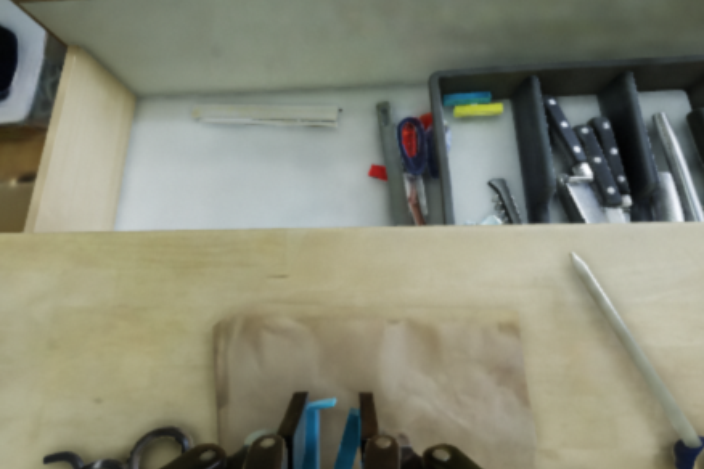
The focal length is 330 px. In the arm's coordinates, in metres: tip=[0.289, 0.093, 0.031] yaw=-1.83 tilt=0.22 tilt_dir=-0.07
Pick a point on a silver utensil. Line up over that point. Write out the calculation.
Silver utensil: at (677, 163)
Spot straight below the gripper: (337, 402)
Gap right in the picture ≈ 0.356 m
Gap up in the picture ≈ 0.202 m
Picture right, in the arm's axes = (cos(yaw), sin(yaw)) = (cos(-1.83), sin(-1.83)) = (-0.256, -0.967)
Picture up, in the arm's axes = (-sin(yaw), cos(yaw)) = (0.967, -0.256)
Move = gap right * picture right + gap up * picture up = 0.356 * (-0.256, -0.967) + 0.202 * (0.967, -0.256) = (0.104, -0.396) m
New position = tip + move = (0.289, 0.093) + (0.104, -0.396) = (0.393, -0.303) m
Distance to move = sqrt(0.104^2 + (-0.396)^2) = 0.409 m
Lined up to begin with (within 0.02 m)? 0.409 >= 0.02, so no
